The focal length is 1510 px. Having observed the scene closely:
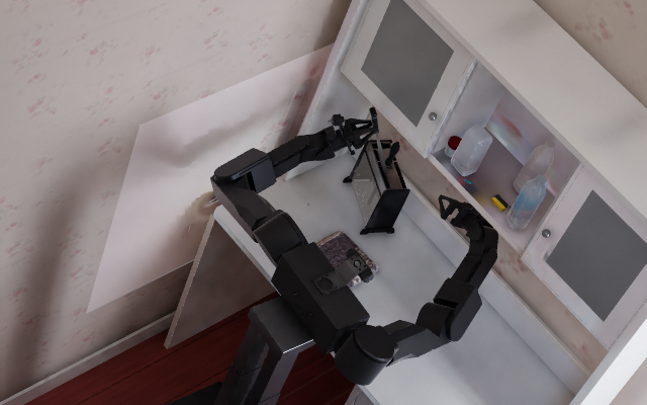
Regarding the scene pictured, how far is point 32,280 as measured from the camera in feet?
14.122

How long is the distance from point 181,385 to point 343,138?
1166 mm

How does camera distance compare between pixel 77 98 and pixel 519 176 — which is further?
pixel 519 176

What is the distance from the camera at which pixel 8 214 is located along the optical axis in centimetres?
393.3

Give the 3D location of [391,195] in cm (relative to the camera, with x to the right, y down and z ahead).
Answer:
(20.8, -2.0, 458.7)

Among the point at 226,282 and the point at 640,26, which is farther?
the point at 226,282

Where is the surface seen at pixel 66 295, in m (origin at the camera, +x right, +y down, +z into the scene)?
(-0.772, 0.277, 4.518)

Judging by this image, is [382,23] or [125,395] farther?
[125,395]

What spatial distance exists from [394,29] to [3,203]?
3.812 feet

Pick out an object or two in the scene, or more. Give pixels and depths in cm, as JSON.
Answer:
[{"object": "translucent bottle", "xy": [527, 211], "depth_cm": 410.9}]

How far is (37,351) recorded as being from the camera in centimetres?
467.9

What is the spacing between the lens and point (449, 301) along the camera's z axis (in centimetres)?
413.9

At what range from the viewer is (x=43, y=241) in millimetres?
4174

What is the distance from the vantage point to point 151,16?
3.692 m

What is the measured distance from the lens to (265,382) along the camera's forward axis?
13.153 ft

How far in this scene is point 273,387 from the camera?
4.047 m

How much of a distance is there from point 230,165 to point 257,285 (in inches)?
40.76

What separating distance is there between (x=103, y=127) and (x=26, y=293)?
67.1 cm
